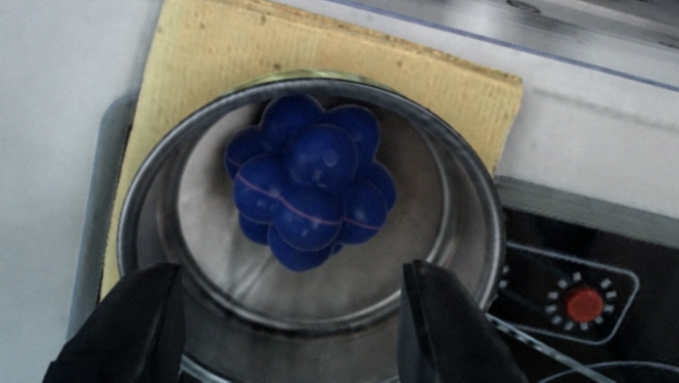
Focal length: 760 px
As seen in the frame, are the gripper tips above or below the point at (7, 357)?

above

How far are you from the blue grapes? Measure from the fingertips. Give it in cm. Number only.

2.6

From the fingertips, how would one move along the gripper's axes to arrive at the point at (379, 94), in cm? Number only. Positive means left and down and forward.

(-2.2, -3.8, +2.6)

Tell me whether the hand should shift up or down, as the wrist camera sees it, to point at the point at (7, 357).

down

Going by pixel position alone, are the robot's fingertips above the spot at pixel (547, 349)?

yes

